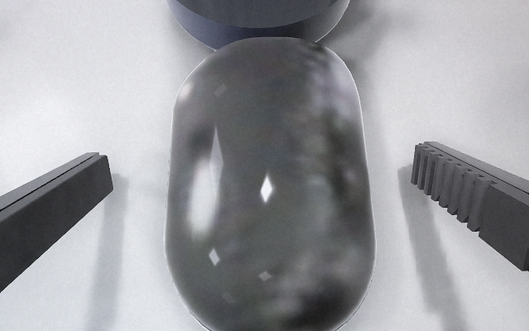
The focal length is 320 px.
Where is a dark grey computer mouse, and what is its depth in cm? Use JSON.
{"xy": [274, 158], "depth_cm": 8.3}
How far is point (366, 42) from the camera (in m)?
0.126
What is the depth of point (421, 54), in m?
0.125
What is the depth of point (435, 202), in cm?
10.9
